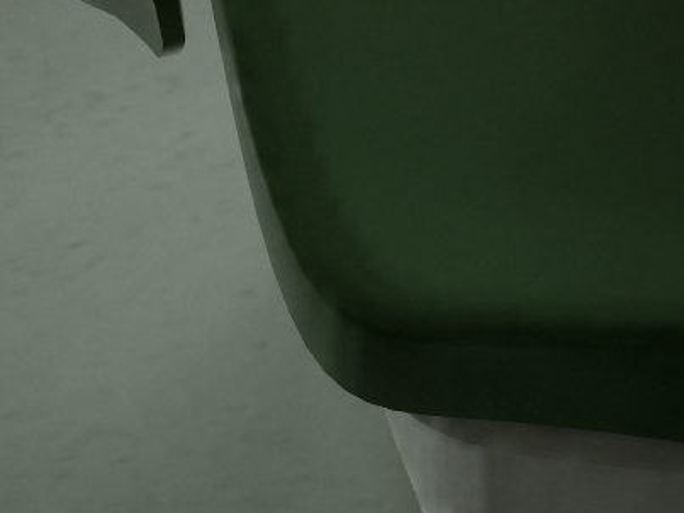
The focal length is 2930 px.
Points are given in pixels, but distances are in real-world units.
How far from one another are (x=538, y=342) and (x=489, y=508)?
0.074m

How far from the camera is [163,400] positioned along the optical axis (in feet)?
1.791

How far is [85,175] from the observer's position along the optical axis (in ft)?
1.863

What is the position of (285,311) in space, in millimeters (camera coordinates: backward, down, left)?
(-554, 10, 11)

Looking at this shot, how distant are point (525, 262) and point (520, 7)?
0.030 m

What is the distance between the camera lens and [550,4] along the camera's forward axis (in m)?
0.324

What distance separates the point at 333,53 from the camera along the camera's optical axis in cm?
32.1

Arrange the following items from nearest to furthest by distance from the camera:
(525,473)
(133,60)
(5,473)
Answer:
(525,473) < (5,473) < (133,60)

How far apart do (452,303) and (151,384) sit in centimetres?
24.0

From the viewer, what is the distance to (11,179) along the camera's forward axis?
1.862 feet

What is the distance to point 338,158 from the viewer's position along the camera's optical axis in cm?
31.7

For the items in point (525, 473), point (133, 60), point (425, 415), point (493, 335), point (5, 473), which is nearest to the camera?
point (493, 335)

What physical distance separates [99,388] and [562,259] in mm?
244

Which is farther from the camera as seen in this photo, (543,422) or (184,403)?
(184,403)

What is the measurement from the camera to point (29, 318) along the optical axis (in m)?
0.554

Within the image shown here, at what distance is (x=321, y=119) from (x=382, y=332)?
2.4 centimetres

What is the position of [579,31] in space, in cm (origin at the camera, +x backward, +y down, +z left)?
(-32.3, -2.5, -2.6)

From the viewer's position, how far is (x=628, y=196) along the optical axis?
1.041ft

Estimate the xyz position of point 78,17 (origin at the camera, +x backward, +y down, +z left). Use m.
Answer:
(-0.584, -0.048, 0.053)

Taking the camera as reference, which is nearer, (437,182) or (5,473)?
(437,182)

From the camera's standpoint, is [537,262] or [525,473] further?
[525,473]

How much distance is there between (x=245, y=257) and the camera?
56.0cm

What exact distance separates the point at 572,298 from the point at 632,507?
67 mm
